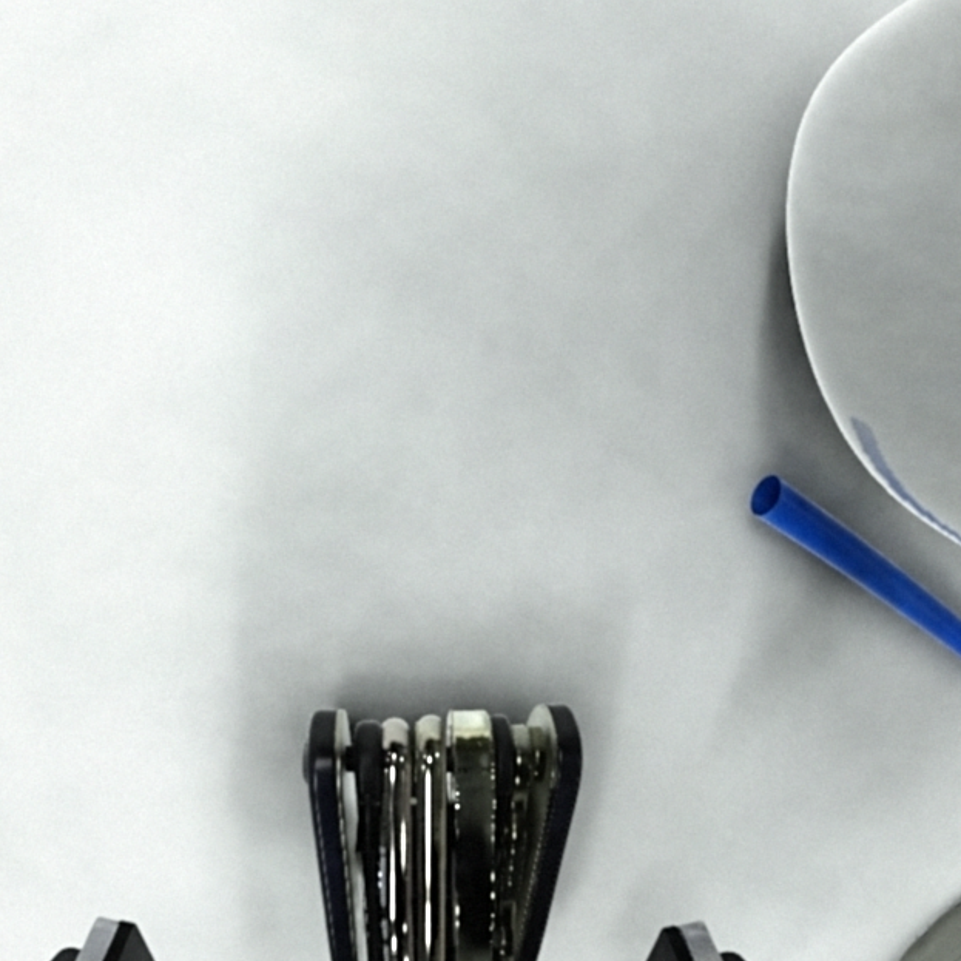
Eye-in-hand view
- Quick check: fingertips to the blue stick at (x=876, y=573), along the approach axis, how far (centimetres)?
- 1.6 cm
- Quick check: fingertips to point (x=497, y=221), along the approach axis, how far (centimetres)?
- 2.5 cm
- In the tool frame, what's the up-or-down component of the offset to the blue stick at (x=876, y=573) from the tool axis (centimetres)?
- up 5.9 cm
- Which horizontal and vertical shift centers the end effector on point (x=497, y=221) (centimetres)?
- right 1.5 cm / up 11.5 cm
